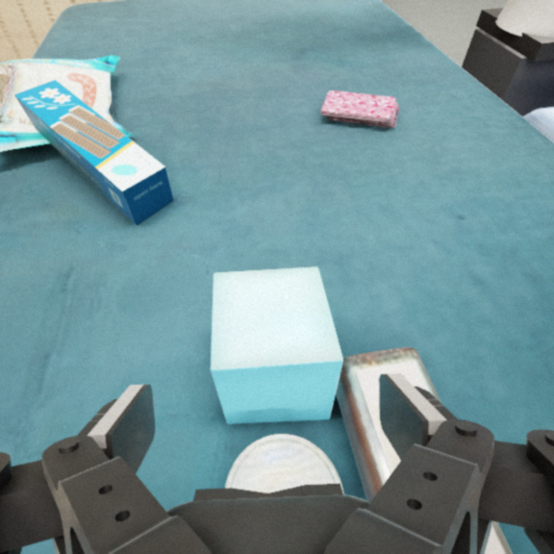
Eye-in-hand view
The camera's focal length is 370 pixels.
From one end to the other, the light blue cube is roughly 10cm.
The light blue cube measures 7cm across.
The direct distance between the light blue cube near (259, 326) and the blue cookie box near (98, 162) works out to 25cm.
